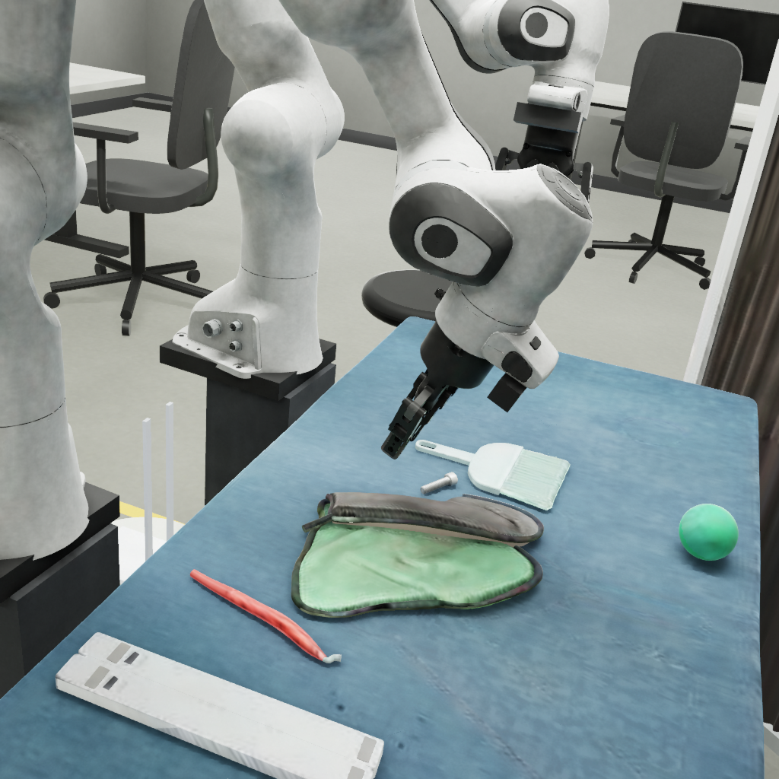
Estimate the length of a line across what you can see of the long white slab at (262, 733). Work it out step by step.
Real span ≈ 27.5 cm
Opposite edges: (69, 660), (374, 776)
Span in pixels = sqrt((374 - 69)^2 + (776 - 660)^2) = 326 px
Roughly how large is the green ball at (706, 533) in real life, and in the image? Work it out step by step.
Real span ≈ 6.3 cm
Opposite edges: (688, 552), (728, 512)
Span in pixels = sqrt((728 - 688)^2 + (552 - 512)^2) = 57 px
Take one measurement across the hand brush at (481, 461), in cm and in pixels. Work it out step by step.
Real span ≈ 19.4 cm
Opposite edges: (416, 441), (560, 486)
Span in pixels = sqrt((560 - 416)^2 + (486 - 441)^2) = 151 px
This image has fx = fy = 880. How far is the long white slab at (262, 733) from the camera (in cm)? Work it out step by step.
Depth = focal length * real span / span in pixels = 880 * 27.5 / 326 = 74.2 cm
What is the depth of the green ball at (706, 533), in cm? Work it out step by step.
Depth = focal length * real span / span in pixels = 880 * 6.3 / 57 = 97.3 cm
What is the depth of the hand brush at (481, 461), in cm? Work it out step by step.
Depth = focal length * real span / span in pixels = 880 * 19.4 / 151 = 113.1 cm
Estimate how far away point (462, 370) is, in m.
0.87
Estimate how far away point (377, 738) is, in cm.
70.0
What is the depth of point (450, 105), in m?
0.85
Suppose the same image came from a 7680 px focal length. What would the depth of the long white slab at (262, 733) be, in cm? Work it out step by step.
Depth = focal length * real span / span in pixels = 7680 * 27.5 / 326 = 647.9 cm
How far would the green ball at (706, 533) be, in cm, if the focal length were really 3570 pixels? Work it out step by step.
Depth = focal length * real span / span in pixels = 3570 * 6.3 / 57 = 394.6 cm
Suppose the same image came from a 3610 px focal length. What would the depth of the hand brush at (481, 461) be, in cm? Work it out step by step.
Depth = focal length * real span / span in pixels = 3610 * 19.4 / 151 = 463.8 cm
